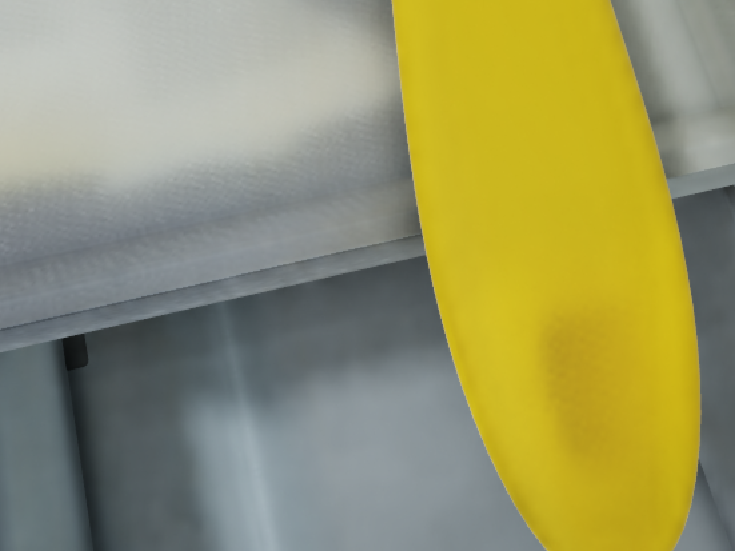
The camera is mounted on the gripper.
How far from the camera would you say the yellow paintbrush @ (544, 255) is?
49 millimeters
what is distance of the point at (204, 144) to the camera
72 millimeters
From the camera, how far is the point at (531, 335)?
47 millimeters
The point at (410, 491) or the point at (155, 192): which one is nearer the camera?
the point at (155, 192)
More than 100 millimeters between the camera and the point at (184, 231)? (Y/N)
N
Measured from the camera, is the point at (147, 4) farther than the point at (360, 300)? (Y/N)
N
